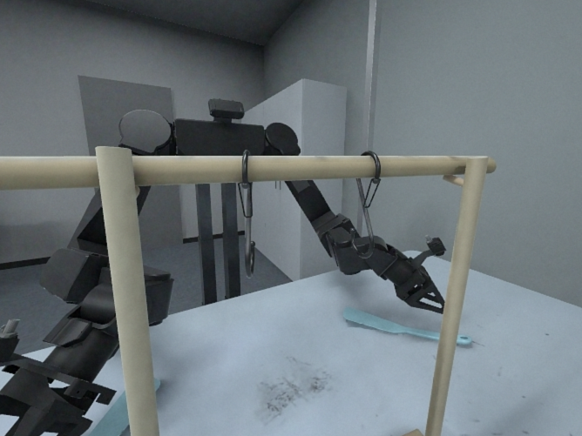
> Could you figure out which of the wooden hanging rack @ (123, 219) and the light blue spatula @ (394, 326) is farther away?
light blue spatula
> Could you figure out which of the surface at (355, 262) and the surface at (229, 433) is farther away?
surface at (355, 262)
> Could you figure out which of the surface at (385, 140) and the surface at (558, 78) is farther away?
surface at (385, 140)
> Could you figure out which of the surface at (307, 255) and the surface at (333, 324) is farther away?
surface at (307, 255)
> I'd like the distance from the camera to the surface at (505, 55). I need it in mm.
1065
